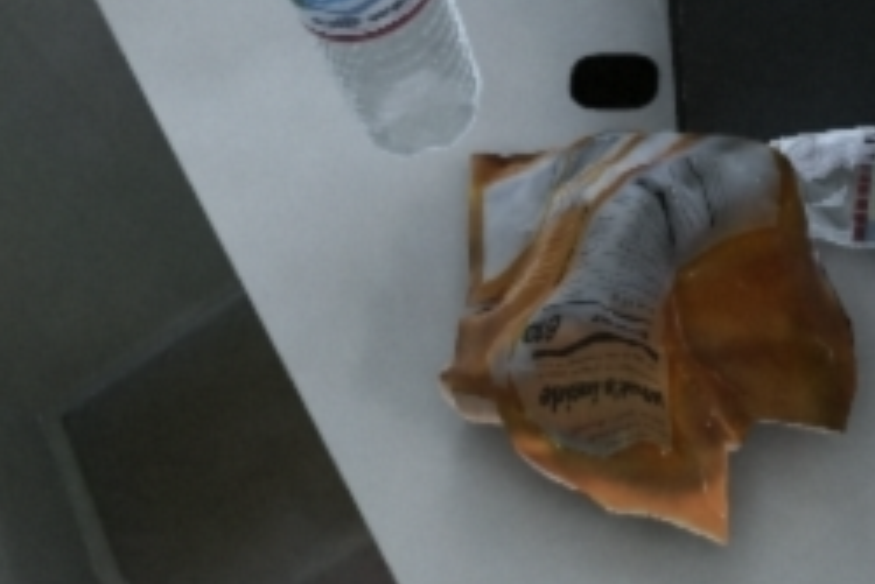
1. Hey, how wide's the orange snack bag seen at (x=607, y=264)? Answer in centimetres.
about 14.7 centimeters
2. How far does the camera sit from the orange snack bag seen at (x=607, y=264)? Answer in centimetres.
about 35.5 centimeters
